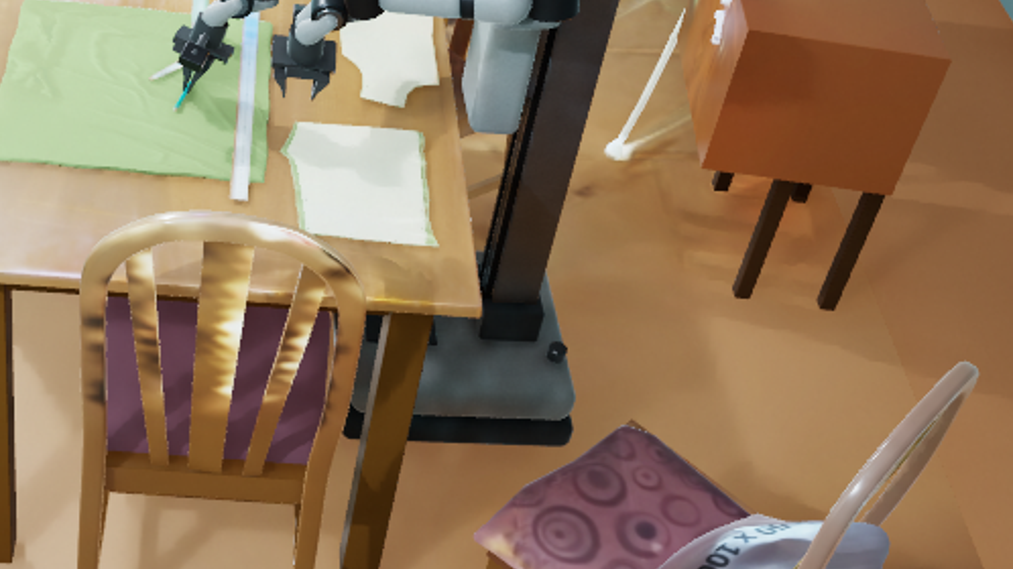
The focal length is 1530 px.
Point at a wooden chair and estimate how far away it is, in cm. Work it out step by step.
Location: (253, 437)
Opposite edges: (83, 440), (335, 453)
Size in pixels = sqrt((335 - 83)^2 + (453 - 440)^2) = 252 px
True size: about 39.9 cm
Depth = focal length * true size / size in pixels = 1530 * 39.9 / 252 = 242.2 cm
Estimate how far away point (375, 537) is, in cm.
288.0
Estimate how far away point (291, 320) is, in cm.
224.2
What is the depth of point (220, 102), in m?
2.73
